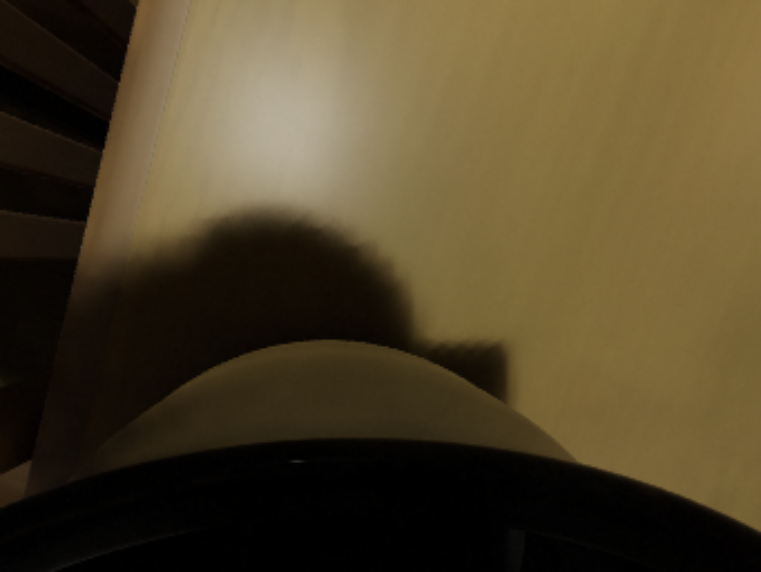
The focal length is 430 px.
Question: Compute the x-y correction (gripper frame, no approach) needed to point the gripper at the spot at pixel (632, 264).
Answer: Right by 14 centimeters, up by 11 centimeters.

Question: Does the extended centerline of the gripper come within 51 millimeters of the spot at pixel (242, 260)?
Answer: No.

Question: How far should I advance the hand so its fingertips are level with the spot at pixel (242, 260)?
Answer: Roughly 4 centimeters.

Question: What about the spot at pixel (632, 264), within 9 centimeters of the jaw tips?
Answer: No.

